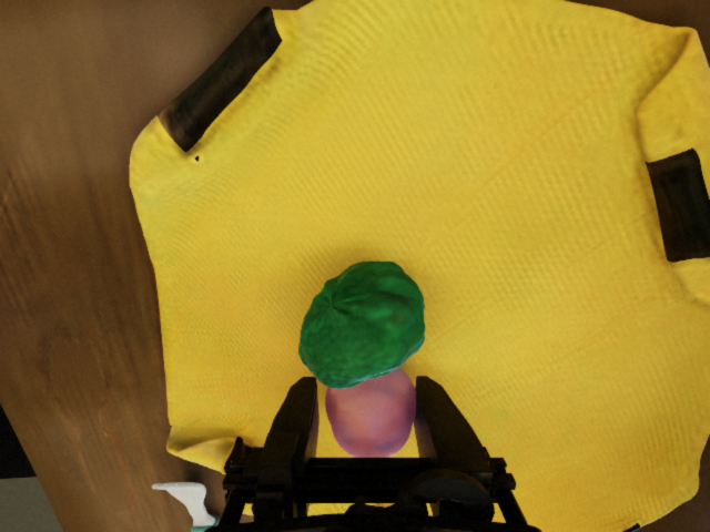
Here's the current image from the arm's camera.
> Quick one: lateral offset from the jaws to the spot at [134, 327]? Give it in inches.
5 in to the left
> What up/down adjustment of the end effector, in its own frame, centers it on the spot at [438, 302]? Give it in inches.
2 in up
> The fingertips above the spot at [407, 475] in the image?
yes
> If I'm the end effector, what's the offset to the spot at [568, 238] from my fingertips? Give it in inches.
4 in to the right, 3 in up, 0 in forward
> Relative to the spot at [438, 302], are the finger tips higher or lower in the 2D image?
lower
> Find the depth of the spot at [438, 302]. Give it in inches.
around 6 in
